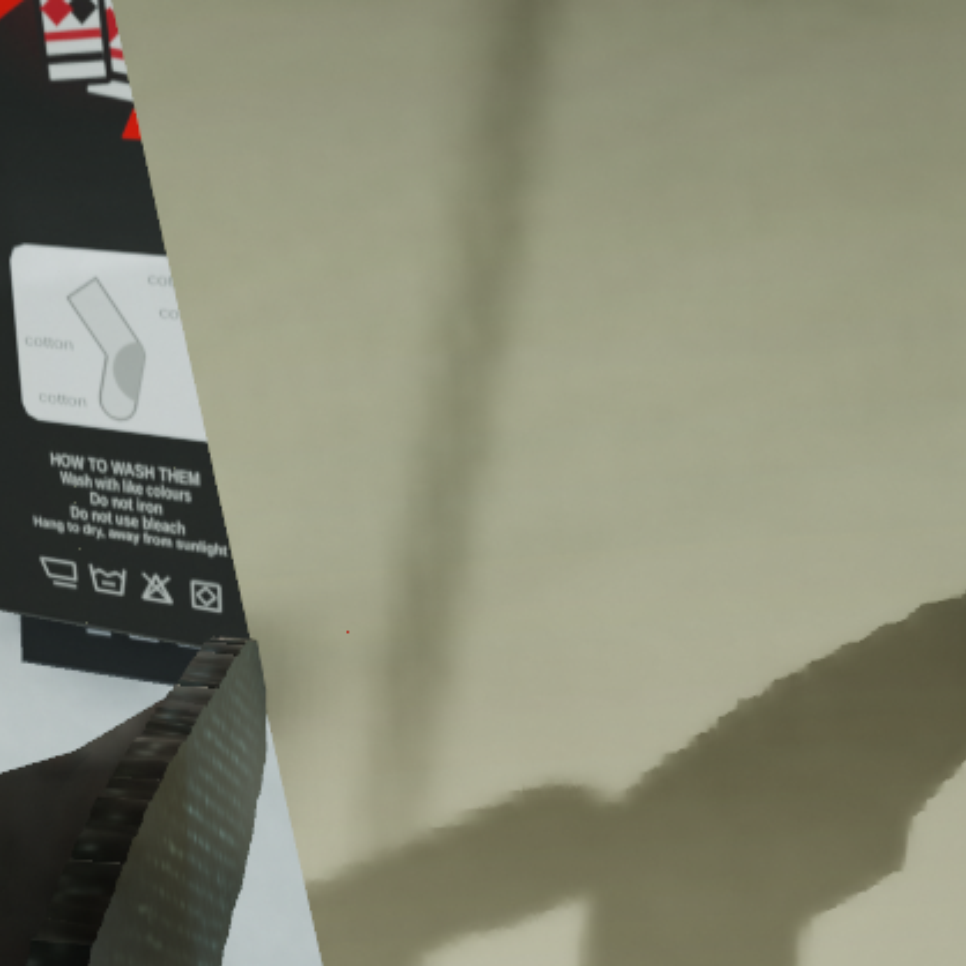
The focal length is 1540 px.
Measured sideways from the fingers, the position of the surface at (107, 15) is 77 mm to the left.
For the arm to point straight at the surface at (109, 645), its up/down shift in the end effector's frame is 59 mm down.
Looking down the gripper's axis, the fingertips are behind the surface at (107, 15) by 137 mm.
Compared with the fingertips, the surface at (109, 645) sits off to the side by 87 mm to the left.
